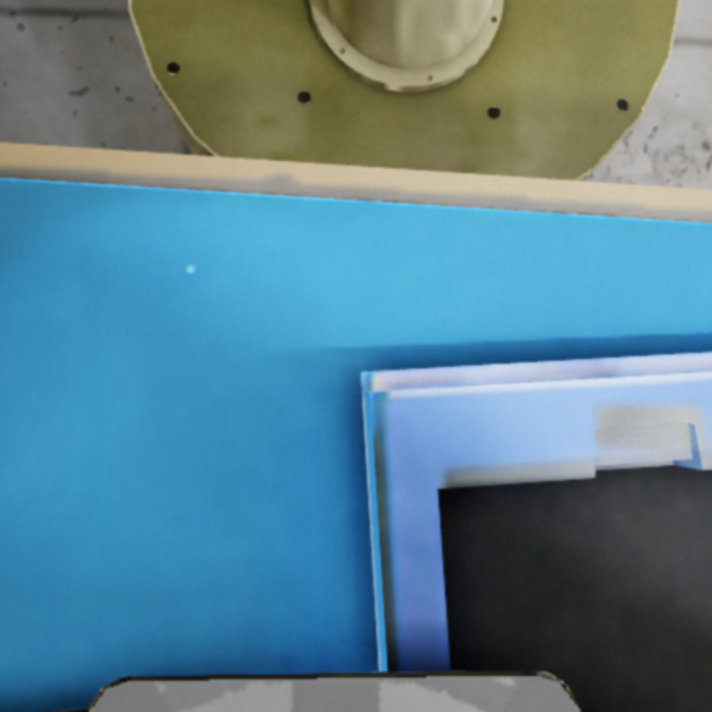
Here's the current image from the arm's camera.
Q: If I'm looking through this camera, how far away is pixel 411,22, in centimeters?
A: 57.8 centimeters
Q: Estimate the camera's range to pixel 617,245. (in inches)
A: 6.0 inches
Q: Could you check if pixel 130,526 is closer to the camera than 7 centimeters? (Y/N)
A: N
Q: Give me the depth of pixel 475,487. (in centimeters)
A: 13.9 centimeters
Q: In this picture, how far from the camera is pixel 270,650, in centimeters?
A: 14.2 centimeters
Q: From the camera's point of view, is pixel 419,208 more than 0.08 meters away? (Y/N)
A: Y
